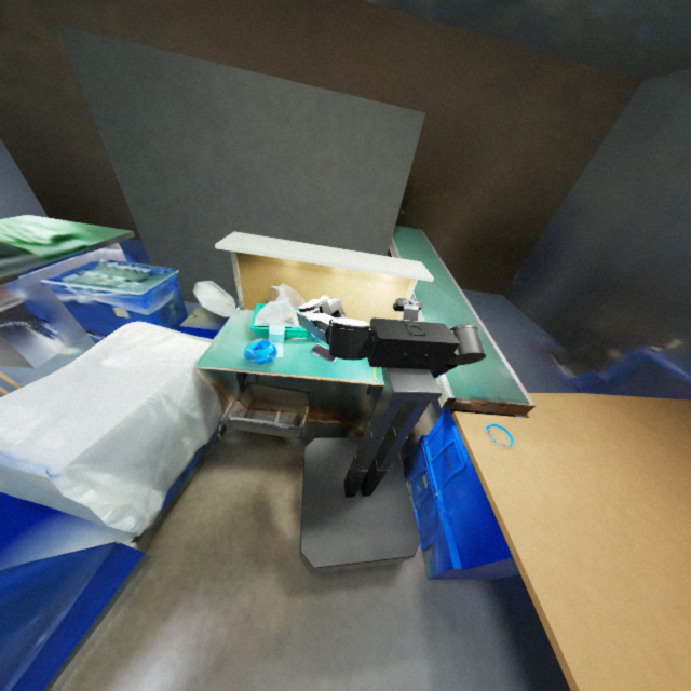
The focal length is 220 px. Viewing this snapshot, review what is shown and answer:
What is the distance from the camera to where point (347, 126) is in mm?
1819

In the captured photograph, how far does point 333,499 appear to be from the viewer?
1205 mm

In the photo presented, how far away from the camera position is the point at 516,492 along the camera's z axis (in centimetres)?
89.1

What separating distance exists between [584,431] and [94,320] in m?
3.246

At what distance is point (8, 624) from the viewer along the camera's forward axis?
0.663 meters

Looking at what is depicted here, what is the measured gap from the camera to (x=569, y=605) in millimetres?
664

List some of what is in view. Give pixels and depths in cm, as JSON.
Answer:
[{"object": "white wrapped box", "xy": [102, 448], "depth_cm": 81.2}, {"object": "grey plastic basket", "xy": [278, 420], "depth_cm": 161.0}, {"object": "clear plastic bag", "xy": [276, 308], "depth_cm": 137.9}, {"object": "blue plastic crate", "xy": [468, 550], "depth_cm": 95.8}]

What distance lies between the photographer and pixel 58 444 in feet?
2.522

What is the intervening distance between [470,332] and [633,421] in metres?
1.499

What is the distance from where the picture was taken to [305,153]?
1.922 metres

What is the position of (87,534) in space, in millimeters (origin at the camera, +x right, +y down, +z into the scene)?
(-1219, 897, 1055)

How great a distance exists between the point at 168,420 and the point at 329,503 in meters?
0.907

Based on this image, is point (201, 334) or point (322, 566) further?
point (201, 334)

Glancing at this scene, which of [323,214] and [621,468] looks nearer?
[621,468]

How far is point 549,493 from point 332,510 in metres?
0.971

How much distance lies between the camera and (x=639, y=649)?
0.617 m

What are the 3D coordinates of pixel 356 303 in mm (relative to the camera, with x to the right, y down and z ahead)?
(80, -293, 1574)

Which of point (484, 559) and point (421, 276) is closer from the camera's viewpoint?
point (484, 559)
